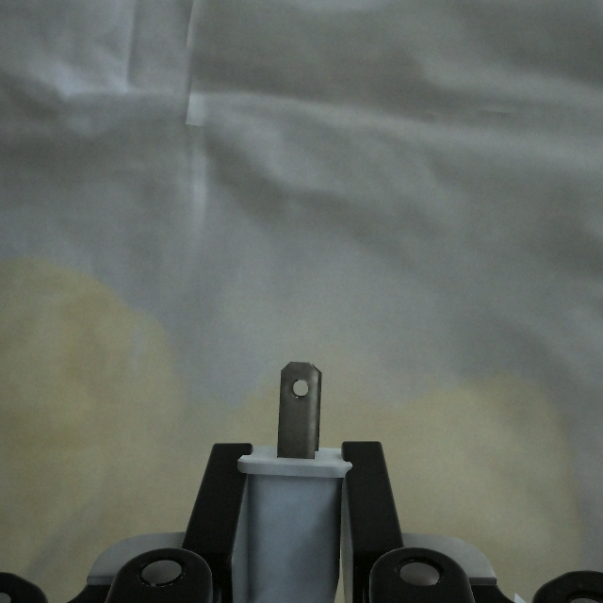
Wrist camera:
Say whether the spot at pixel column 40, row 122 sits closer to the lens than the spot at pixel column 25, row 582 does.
no
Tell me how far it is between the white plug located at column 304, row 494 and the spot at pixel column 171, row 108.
189 millimeters
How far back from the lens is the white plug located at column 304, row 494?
113 millimeters
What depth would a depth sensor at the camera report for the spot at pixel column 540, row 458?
257 millimeters
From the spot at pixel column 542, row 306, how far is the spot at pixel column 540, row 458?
57 millimeters
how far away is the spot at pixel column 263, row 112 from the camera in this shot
264 millimeters
